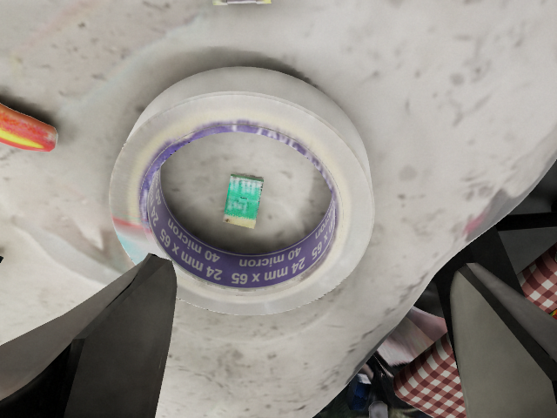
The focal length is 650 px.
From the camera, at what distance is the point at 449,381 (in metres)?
0.934

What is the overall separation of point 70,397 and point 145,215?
0.542 feet

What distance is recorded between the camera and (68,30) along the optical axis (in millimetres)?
240

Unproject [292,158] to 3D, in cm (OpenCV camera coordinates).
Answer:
(0.6, -2.1, 26.4)

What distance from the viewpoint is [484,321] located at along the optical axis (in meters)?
0.117

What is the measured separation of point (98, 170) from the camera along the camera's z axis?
0.892 feet

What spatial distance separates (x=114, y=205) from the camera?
0.818 ft

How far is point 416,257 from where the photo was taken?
0.289m

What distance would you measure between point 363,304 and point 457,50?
0.411 ft

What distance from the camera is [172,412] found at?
35.2cm

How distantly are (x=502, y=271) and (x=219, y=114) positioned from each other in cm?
32.7

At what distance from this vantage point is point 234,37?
23.9 centimetres

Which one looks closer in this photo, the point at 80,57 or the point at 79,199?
the point at 80,57

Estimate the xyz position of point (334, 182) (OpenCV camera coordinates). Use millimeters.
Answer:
(21, -10, 239)

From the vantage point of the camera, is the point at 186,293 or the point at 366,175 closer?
the point at 366,175

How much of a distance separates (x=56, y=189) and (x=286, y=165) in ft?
0.327

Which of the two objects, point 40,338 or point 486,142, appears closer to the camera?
point 40,338
